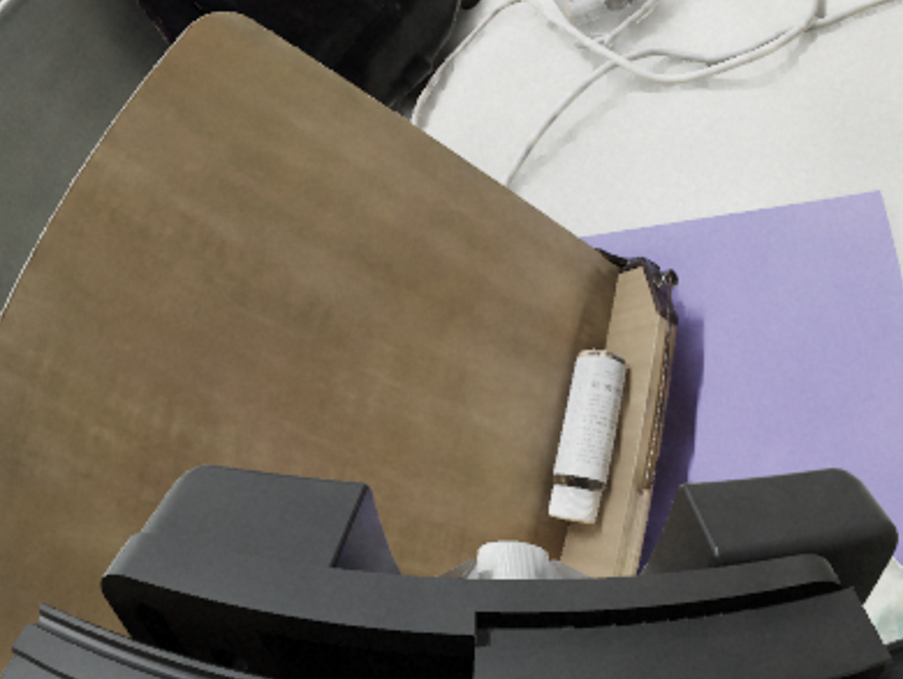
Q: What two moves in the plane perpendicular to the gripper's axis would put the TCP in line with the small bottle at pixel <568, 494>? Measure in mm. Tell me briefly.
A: It's 24 millimetres to the right and 36 millimetres down.
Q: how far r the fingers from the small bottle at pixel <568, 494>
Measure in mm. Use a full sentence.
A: Distance from the claw tips to the small bottle at pixel <568, 494> is estimated at 84 millimetres.
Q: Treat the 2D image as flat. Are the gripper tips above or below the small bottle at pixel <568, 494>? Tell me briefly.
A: In the 2D image, the gripper tips are below the small bottle at pixel <568, 494>.
